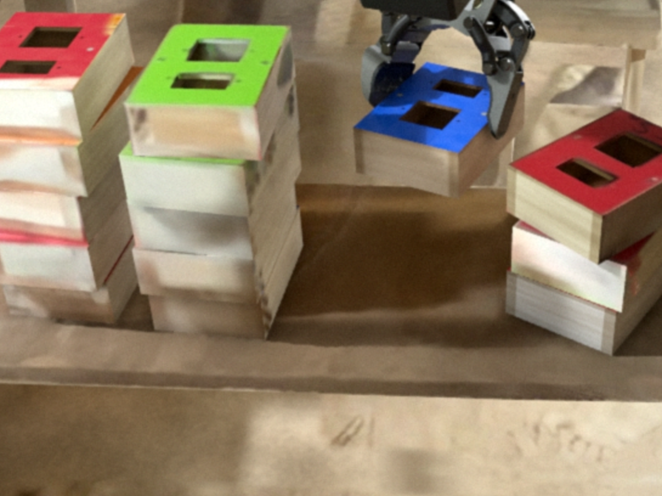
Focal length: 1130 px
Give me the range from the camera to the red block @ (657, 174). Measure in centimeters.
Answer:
The red block @ (657, 174) has a depth from the camera of 71.9 cm.
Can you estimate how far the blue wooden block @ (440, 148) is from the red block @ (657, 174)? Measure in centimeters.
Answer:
The 3D distance between the red block @ (657, 174) and the blue wooden block @ (440, 148) comes to 14.4 cm.
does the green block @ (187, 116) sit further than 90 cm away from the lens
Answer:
nope
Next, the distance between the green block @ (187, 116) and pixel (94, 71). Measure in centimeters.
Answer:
Pixel (94, 71) lies at a distance from the green block @ (187, 116) of about 9.3 cm.
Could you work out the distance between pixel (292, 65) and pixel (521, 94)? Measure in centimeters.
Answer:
In the real scene, pixel (292, 65) and pixel (521, 94) are separated by 17.8 cm, point to point.
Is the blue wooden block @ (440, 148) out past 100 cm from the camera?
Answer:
nope
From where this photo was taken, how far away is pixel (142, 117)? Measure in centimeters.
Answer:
The depth at pixel (142, 117) is 68.6 cm.
